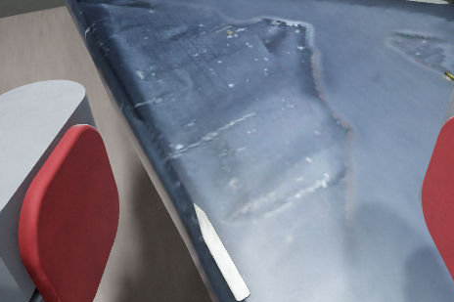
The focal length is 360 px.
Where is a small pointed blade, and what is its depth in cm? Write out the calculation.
Location: (218, 257)
Opposite edges: (193, 205), (244, 298)
Size in the image = √((244 - 193)² + (298 - 205)²) = 106 px
True size ≈ 3.4 cm
Depth = focal length × true size / size in the image = 360 × 3.4 / 106 = 11.5 cm
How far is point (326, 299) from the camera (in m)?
0.103
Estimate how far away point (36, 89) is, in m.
0.078
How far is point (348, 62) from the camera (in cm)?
17.4
